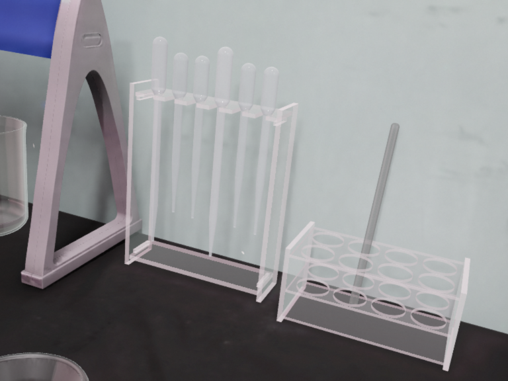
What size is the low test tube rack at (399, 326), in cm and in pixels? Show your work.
Real span ≈ 15.6 cm
Edge pixels: (282, 272), (461, 315)
Span in pixels = √((461 - 282)² + (315 - 272)²) = 184 px
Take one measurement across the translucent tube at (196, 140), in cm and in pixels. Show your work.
Real span ≈ 16.2 cm
Edge pixels: (192, 218), (202, 55)
Span in pixels = √((202 - 192)² + (218 - 55)²) = 163 px
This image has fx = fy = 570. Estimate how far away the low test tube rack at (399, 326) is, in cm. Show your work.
Depth = focal length × real span / span in pixels = 570 × 15.6 / 184 = 48.3 cm
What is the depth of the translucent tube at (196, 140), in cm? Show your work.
Depth = focal length × real span / span in pixels = 570 × 16.2 / 163 = 56.7 cm
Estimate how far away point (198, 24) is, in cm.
57.8
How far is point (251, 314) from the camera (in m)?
0.529
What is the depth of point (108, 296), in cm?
53.1
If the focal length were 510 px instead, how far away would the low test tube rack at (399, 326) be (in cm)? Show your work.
Depth = focal length × real span / span in pixels = 510 × 15.6 / 184 = 43.2 cm
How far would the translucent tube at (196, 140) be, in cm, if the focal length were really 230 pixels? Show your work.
Depth = focal length × real span / span in pixels = 230 × 16.2 / 163 = 22.9 cm
